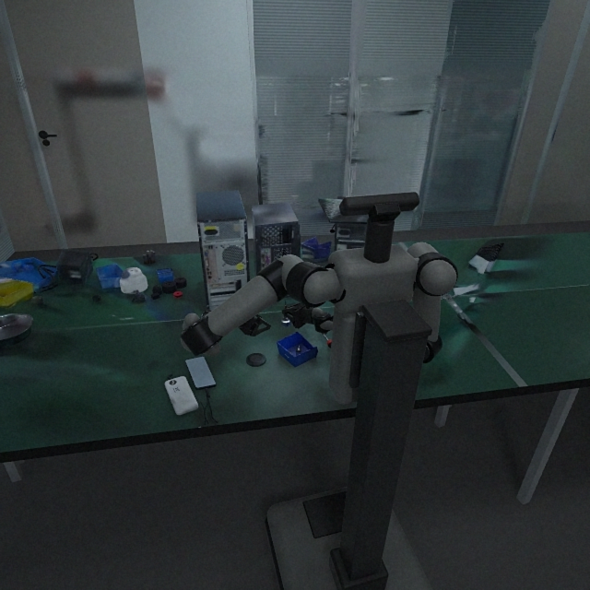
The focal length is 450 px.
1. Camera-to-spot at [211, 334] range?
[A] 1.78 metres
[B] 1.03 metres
[B] 1.03 metres
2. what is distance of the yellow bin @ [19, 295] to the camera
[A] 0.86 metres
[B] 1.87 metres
[B] 1.87 metres
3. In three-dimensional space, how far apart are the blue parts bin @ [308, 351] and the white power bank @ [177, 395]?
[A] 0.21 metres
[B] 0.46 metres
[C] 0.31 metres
[B] 0.46 metres
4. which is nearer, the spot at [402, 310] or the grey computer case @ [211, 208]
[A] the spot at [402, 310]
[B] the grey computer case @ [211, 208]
[A] the spot at [402, 310]
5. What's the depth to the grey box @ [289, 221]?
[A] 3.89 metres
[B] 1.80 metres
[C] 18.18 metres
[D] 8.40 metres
[B] 1.80 metres
